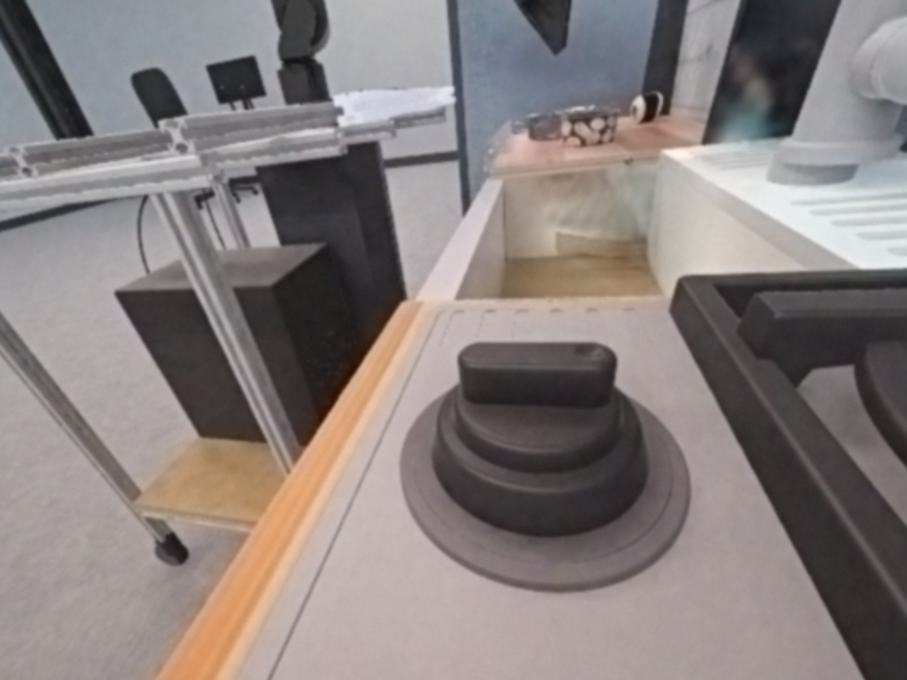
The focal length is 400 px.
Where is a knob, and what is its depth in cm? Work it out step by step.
Location: (502, 438)
Edge pixels: (432, 440), (644, 440)
Size in the image = 644 - 432 = 212 px
True size ≈ 3.2 cm
Depth = focal length · true size / size in the image = 400 · 3.2 / 212 = 6.0 cm
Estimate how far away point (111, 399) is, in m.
1.148
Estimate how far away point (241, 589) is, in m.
0.071
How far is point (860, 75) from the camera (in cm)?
18.5
